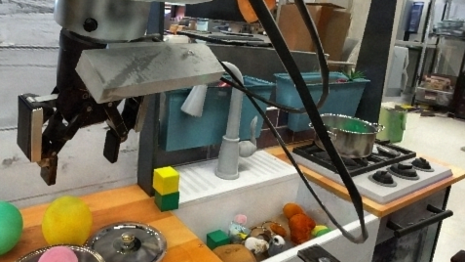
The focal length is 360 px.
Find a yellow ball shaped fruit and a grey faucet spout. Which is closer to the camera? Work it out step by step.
Yellow ball shaped fruit: at (61, 227), depth ≈ 40.6 cm
Grey faucet spout: at (234, 130), depth ≈ 65.6 cm
Compare the depths: 40.6 < 65.6
Closer to the camera: yellow ball shaped fruit
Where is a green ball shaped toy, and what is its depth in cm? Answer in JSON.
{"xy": [5, 224], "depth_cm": 39.9}
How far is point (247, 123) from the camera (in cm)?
72.8
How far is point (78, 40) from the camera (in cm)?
32.0
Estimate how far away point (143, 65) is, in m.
0.28
